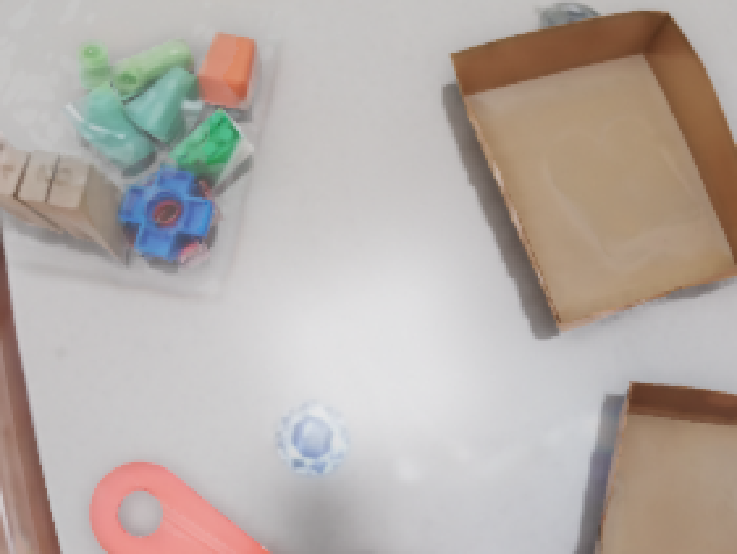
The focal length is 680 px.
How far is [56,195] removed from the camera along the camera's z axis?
255 millimetres

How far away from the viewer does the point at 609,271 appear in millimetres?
325

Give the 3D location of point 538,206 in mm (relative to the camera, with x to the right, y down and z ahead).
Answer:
(84, -36, 330)

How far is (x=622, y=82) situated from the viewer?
0.348m

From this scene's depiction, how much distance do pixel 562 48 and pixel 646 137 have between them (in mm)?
64

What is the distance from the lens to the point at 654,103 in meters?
0.347

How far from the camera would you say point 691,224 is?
1.093 ft

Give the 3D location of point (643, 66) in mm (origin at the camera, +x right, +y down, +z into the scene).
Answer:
(153, -120, 351)

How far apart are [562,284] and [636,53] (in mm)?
144

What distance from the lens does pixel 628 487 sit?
0.996 ft

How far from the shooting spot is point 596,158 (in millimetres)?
338

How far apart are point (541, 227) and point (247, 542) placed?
20.5cm

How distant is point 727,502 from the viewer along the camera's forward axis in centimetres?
30.5

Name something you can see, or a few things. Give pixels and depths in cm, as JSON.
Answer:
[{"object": "brown cardboard tray", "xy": [591, 153], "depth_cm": 33.8}]

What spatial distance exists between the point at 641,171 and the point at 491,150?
0.081m
